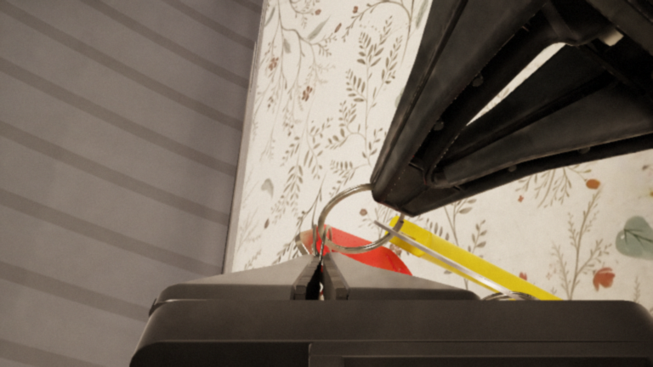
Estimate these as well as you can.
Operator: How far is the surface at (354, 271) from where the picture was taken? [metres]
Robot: 0.13 metres
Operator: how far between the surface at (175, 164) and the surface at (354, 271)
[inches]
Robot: 23 inches
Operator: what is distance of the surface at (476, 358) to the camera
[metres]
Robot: 0.09 metres
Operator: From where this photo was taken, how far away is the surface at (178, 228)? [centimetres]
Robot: 66 centimetres
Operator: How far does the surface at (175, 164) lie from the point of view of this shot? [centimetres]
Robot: 69 centimetres
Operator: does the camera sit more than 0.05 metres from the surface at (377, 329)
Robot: yes
